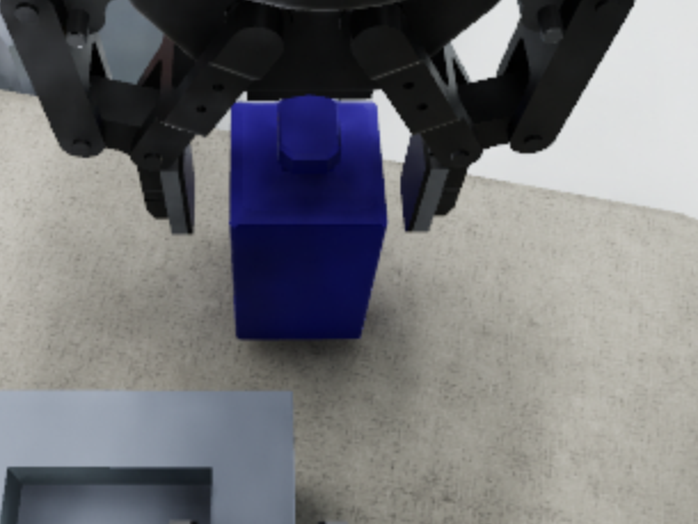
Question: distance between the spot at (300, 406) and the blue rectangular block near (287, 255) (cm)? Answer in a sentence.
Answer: In the real scene, the spot at (300, 406) and the blue rectangular block near (287, 255) are separated by 6.6 centimeters, point to point.

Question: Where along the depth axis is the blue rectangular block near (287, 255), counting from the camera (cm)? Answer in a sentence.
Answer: The blue rectangular block near (287, 255) appears at a camera distance of 26.0 centimeters.

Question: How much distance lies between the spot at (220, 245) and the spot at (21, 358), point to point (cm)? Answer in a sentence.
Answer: The real-world distance between the spot at (220, 245) and the spot at (21, 358) is approximately 8.2 centimeters.

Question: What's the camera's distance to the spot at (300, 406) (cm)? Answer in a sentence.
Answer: The distance between the lens and the spot at (300, 406) is 30.2 centimeters.

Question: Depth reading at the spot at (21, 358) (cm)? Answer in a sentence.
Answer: By my estimate, the spot at (21, 358) is 30.0 centimeters from the camera.

